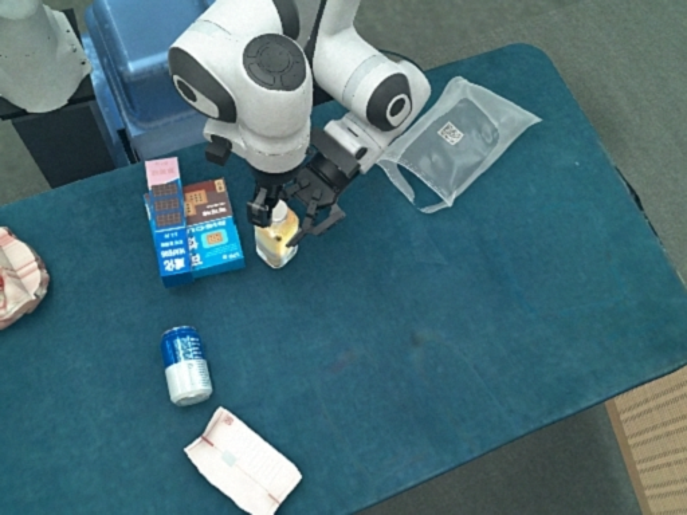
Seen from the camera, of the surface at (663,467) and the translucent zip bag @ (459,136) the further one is the surface at (663,467).
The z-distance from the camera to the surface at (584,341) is 1.31 m.
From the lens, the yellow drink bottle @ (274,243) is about 1.21 m away.
